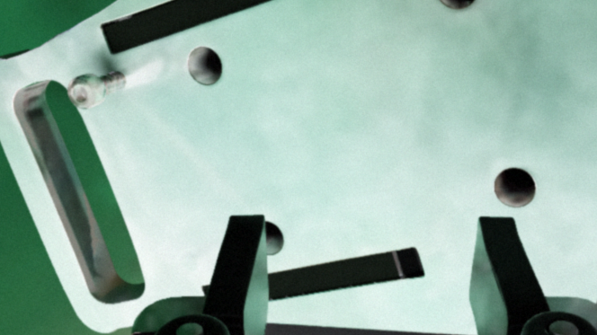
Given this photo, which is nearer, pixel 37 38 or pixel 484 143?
pixel 484 143

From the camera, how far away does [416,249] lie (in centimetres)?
29.2

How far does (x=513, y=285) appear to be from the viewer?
0.137 metres

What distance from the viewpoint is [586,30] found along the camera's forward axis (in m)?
0.246

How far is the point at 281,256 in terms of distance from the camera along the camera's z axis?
1.037 feet

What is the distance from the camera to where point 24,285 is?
0.501m

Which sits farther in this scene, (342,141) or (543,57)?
(342,141)

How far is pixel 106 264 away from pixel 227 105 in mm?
114

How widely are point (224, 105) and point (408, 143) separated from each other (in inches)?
2.85

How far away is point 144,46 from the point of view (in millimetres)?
311

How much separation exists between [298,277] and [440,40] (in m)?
0.111

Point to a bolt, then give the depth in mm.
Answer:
(86, 84), 297 mm

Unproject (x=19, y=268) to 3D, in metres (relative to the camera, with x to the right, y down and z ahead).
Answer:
(-0.164, 0.060, 0.487)

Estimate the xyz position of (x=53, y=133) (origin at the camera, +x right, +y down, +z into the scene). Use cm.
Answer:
(-10.7, -1.5, 36.2)

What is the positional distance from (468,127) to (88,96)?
0.451ft

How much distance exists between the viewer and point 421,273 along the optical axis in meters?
0.298

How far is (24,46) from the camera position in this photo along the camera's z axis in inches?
16.15

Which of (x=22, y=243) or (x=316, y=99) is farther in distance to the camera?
(x=22, y=243)
